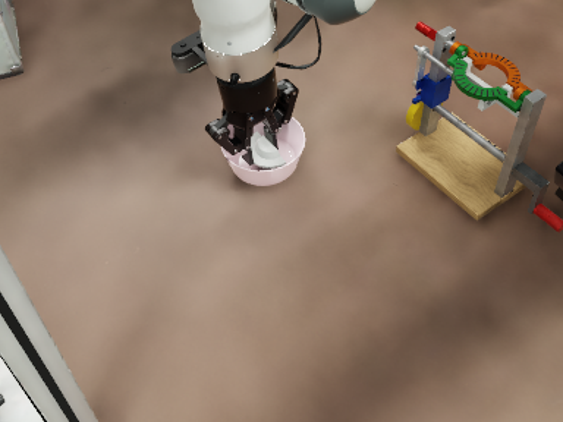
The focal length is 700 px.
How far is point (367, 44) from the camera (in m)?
1.18
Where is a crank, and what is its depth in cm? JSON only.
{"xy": [537, 180], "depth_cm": 87.5}
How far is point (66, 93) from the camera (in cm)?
115.0
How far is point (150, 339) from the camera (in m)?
0.85
